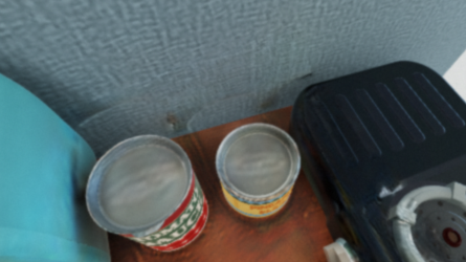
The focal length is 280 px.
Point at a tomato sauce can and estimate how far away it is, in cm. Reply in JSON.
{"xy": [160, 194], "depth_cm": 17.7}
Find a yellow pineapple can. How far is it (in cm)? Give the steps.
Position in the image: (265, 152)
Opposite edges: (237, 212), (272, 124)
Apparent size = √((272 − 237)² + (212 − 124)²) = 95 px
True size ≈ 8.1 cm
Distance from the camera = focal length × true size ÷ apparent size = 280 × 8.1 ÷ 95 = 23.9 cm
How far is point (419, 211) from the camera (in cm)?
21.4
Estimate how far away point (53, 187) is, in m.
0.154
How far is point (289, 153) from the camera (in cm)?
22.8
